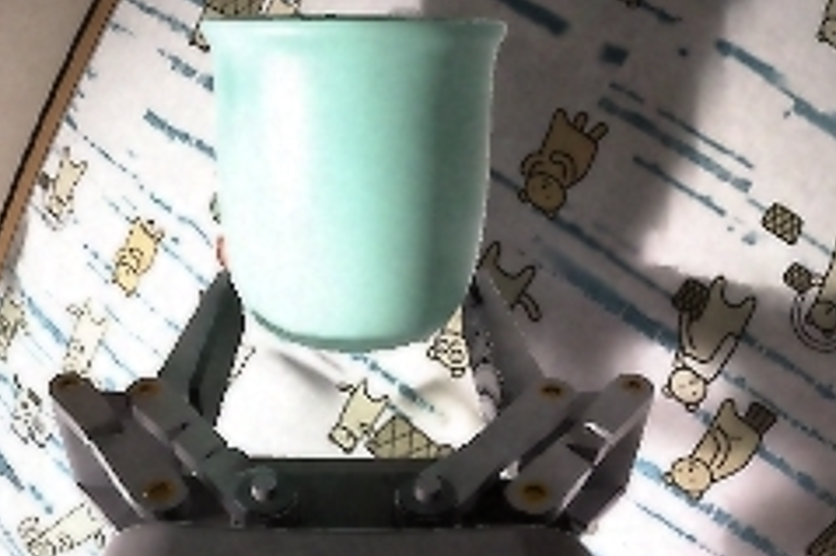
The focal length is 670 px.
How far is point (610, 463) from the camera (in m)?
0.139
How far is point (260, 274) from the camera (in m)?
0.175
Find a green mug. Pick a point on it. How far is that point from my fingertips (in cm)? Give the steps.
Where the fingertips would meet: pixel (352, 287), depth ≈ 22.0 cm
Green mug: pixel (376, 271), depth ≈ 16.4 cm
Ahead = object depth - fingertip depth = 16.4 - 22.0 = -5.6 cm
Right of the fingertips ≈ 0.6 cm
Down from the fingertips ≈ -1.2 cm
Straight-line distance = √(ahead² + right² + down²) = √((-5.6)² + 0.6² + (-1.2)²) = 5.8 cm
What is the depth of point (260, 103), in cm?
16.0
